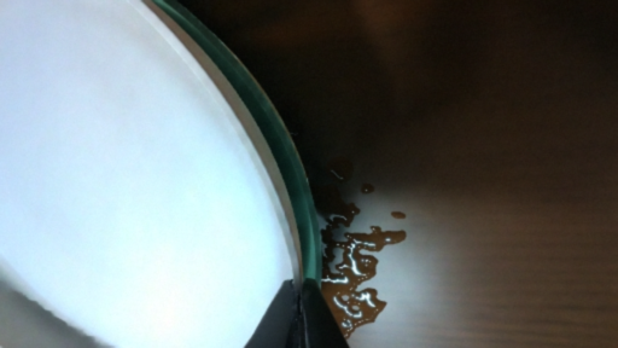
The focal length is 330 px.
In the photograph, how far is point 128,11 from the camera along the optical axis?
0.087 meters

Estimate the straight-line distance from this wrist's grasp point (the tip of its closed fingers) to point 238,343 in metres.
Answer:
0.054

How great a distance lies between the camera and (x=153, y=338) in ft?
0.481

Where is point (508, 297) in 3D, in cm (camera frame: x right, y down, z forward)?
(7.0, 4.3, 11.7)

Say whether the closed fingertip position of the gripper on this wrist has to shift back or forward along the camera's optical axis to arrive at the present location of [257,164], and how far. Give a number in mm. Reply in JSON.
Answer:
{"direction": "back", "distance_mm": 23}

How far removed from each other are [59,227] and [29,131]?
1.61 inches

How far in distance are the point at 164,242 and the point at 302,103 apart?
6.9 cm

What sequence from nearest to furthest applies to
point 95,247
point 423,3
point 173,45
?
point 173,45, point 423,3, point 95,247

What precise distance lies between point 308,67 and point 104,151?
2.84 inches

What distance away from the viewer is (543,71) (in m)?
0.088

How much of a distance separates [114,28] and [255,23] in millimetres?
39

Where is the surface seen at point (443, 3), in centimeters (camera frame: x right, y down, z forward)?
(3.6, -4.5, 8.8)

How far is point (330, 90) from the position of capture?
0.105 m

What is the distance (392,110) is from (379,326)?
9.0 cm

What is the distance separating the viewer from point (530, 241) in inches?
4.20

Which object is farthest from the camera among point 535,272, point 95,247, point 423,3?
point 95,247

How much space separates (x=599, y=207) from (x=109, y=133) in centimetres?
15.0

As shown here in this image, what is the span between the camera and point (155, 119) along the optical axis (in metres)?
0.098

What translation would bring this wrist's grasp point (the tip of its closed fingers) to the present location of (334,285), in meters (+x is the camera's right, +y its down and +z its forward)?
(0.013, 0.010, 0.041)

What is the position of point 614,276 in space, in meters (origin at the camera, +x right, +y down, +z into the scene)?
(0.096, 0.032, 0.104)

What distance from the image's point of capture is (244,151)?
0.306 feet

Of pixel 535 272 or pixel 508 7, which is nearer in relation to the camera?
pixel 508 7

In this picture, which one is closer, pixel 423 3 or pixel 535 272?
pixel 423 3

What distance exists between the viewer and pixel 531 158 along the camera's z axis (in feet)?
0.319

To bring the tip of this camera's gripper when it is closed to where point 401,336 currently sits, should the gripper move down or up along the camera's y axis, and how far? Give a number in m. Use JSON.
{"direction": "down", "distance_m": 0.031}

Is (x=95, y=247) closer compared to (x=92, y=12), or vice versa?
(x=92, y=12)

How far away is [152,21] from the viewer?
0.211 feet
